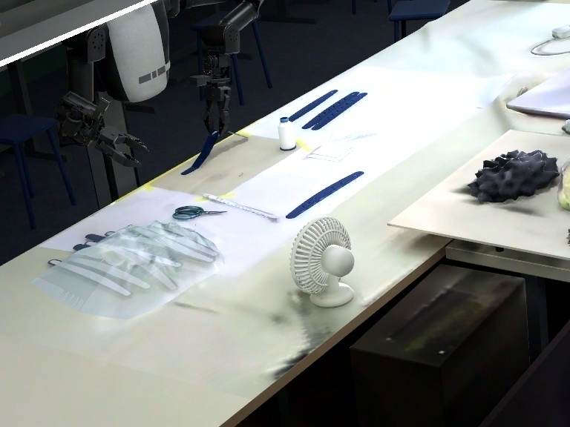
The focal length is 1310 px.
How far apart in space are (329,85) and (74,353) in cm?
205.8

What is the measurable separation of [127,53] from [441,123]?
1136 millimetres

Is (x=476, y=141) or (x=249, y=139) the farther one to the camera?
(x=249, y=139)

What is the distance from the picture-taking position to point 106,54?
434.2 centimetres

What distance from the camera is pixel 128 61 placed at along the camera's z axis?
4.355 meters

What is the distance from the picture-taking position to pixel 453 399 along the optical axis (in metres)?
3.303

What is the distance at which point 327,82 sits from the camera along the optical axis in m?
5.208

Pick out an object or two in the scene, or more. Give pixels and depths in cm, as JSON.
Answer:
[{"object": "scissors", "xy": [194, 213], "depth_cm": 416.7}, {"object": "small white desk fan", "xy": [320, 264], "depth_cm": 346.4}, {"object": "clear plastic bag", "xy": [172, 249], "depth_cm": 384.6}, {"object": "blue strap", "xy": [212, 141], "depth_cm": 458.6}]

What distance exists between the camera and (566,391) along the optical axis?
3083 mm

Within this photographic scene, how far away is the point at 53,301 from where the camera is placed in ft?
12.304

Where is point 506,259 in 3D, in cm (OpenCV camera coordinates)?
(61.5, 12.9, 364.1)

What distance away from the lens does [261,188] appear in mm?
4307

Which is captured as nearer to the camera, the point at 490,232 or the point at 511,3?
the point at 490,232

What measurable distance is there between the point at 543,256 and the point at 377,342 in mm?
581

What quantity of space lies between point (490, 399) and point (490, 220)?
51.1 centimetres

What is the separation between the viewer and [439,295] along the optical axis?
139.83 inches

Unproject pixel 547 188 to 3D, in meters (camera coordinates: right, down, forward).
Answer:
(0.764, -0.072, 3.820)

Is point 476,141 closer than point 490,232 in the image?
No
